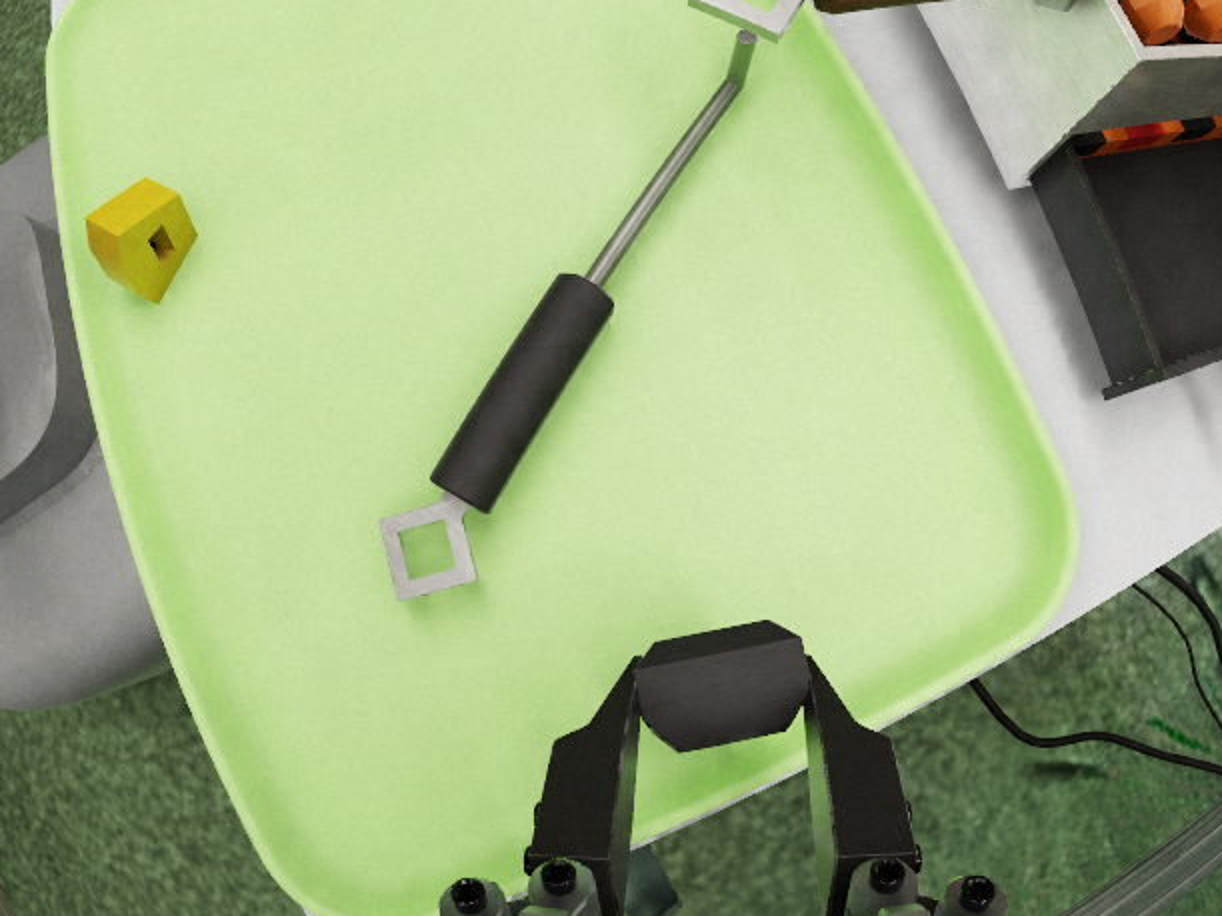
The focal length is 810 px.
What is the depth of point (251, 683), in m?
0.211
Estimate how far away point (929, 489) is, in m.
0.236
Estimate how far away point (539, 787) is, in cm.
21.9
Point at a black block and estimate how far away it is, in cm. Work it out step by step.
Position in the image: (703, 685)
Edge pixels: (638, 703), (809, 669)
Size in pixels = sqrt((809 - 638)^2 + (703 - 669)^2) = 174 px
Actual size ≈ 3.4 cm
Distance from the camera = focal length * actual size / size in pixels = 810 * 3.4 / 174 = 15.8 cm
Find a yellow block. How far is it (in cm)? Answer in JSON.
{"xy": [137, 241], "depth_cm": 18.9}
